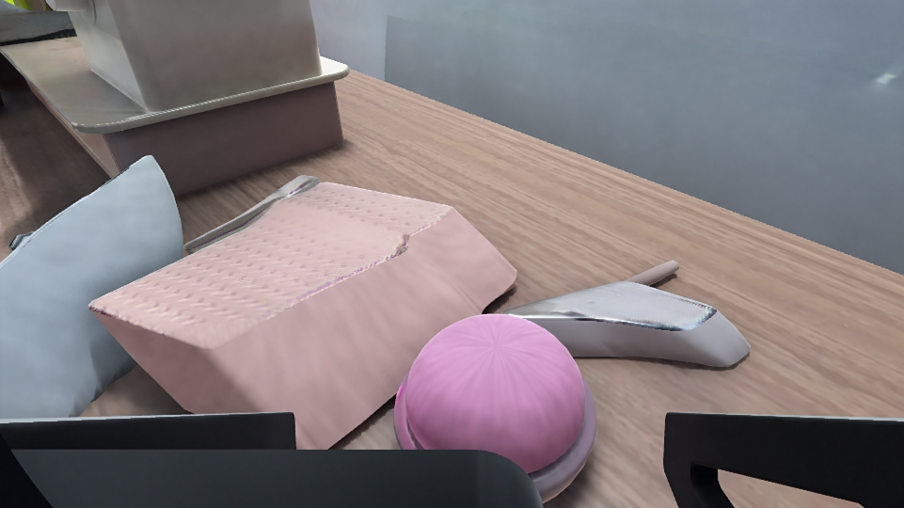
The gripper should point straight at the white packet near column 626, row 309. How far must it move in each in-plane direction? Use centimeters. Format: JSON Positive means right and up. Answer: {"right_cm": 6.2, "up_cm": 1.3}
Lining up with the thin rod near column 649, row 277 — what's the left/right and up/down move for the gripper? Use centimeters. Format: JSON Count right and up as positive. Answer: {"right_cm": 8.4, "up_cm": 2.1}
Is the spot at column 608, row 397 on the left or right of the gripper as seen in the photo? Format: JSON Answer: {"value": "right"}
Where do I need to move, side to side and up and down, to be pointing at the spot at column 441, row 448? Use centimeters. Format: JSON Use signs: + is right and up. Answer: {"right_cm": -1.1, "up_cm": -1.4}
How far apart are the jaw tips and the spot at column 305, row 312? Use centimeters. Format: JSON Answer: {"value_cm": 9.8}
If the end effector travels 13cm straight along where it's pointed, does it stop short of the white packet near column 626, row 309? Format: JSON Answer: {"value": false}
